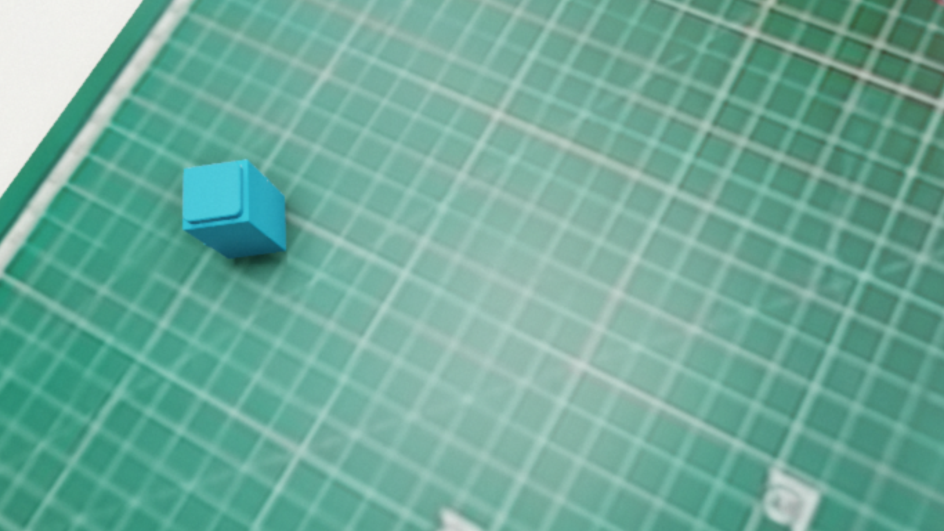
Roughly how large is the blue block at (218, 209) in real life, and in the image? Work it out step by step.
Physical span: about 2.6 cm
Edges: (182, 211), (284, 206)
Apparent span = sqrt((284 - 182)^2 + (211 - 206)^2) = 102 px
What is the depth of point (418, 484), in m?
0.14
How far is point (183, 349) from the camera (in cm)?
15.5
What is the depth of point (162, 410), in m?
0.15
